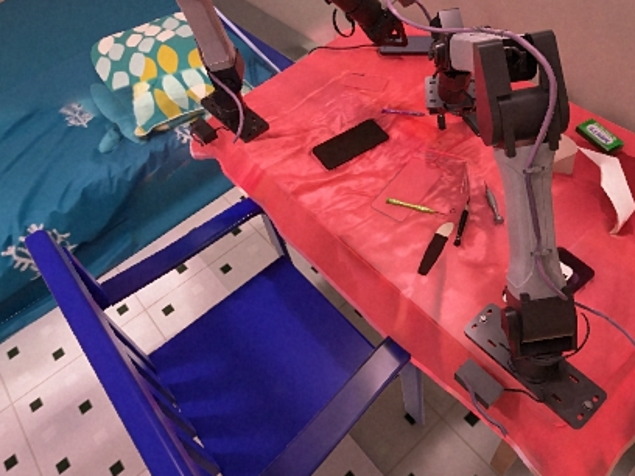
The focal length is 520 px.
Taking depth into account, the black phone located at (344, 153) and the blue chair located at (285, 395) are 0.52 m apart.
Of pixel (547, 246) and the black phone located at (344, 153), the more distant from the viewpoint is the black phone located at (344, 153).
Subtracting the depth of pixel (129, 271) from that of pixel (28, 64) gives 0.90 m.
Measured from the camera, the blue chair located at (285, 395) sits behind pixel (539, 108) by 0.50 m.
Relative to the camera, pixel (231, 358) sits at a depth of 1.15 m.
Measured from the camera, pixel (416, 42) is 1.28 m away.
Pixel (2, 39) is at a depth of 2.11 m.
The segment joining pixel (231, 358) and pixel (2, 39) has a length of 1.81 m.
